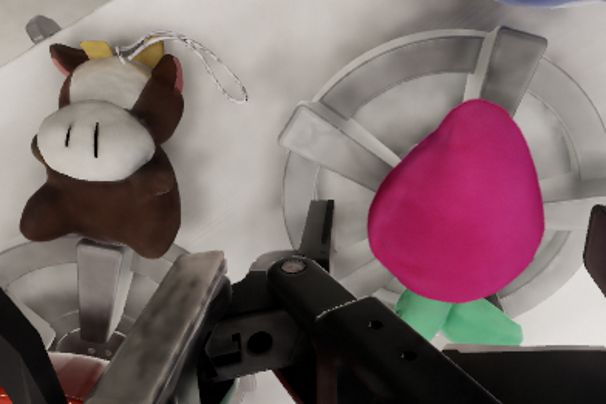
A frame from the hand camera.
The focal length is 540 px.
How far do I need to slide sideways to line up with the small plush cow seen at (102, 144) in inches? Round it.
Left: 4 in

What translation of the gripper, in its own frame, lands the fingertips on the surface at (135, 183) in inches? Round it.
Left: 4 in, up: 0 in, forward: 1 in

